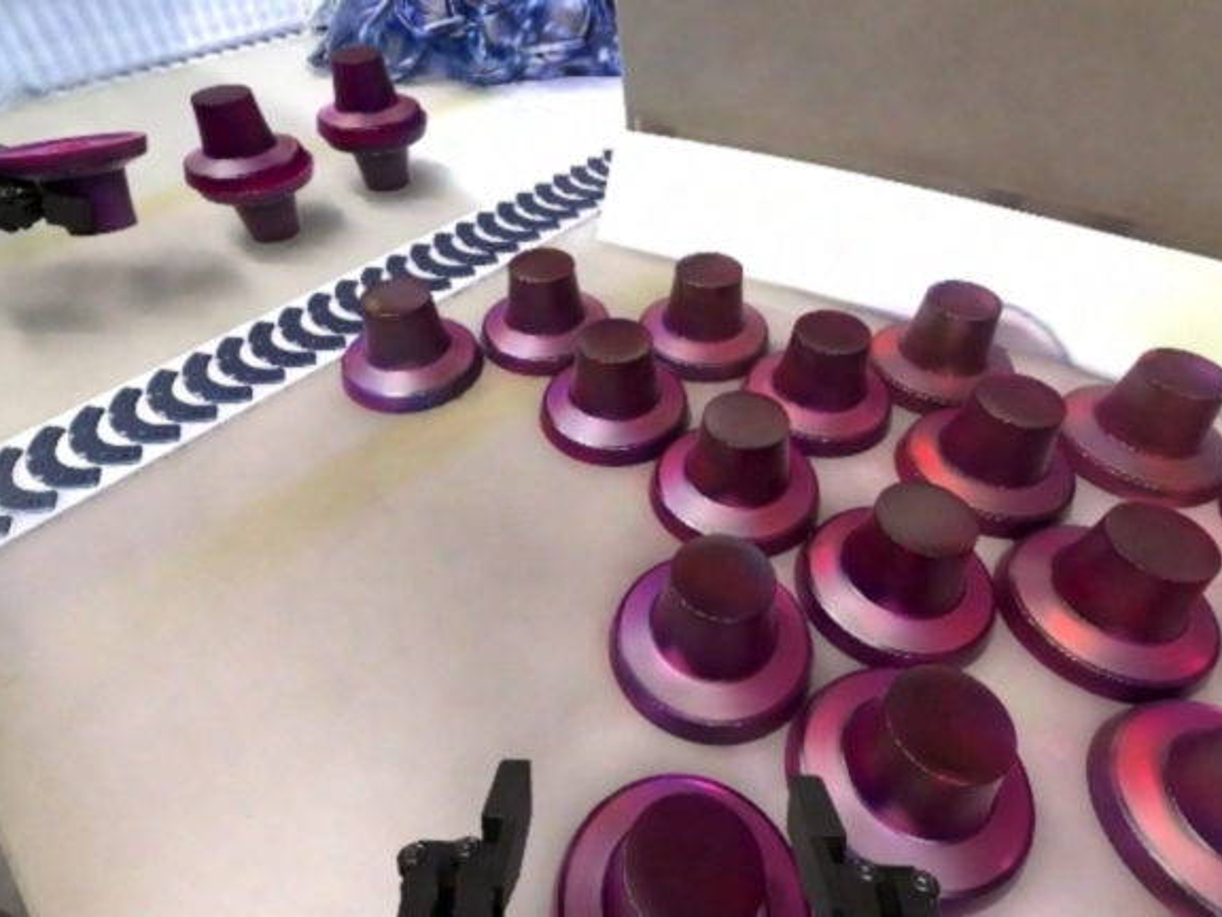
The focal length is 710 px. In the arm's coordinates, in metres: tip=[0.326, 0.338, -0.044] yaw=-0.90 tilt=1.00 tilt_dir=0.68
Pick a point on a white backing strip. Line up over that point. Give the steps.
White backing strip: at (26, 480)
Where the gripper would land: (655, 835)
Error right in the picture ~ -0.299 m
Error up in the picture ~ 0.154 m
Picture right, in the arm's axes = (cos(yaw), sin(yaw)) = (cos(-0.90), sin(-0.90)) = (0.622, -0.783)
Picture up, in the arm's axes = (-sin(yaw), cos(yaw)) = (0.783, 0.622)
Move = error right * picture right + error up * picture up = -0.299 * (0.622, -0.783) + 0.154 * (0.783, 0.622) = (-0.065, 0.330) m
New position = tip + move = (0.326, 0.338) + (-0.065, 0.330) = (0.261, 0.668) m
Length of the move = sqrt((-0.065)**2 + 0.330**2) = 0.336 m
Lined up before the move (within 0.02 m)? 0.336 >= 0.02, so no
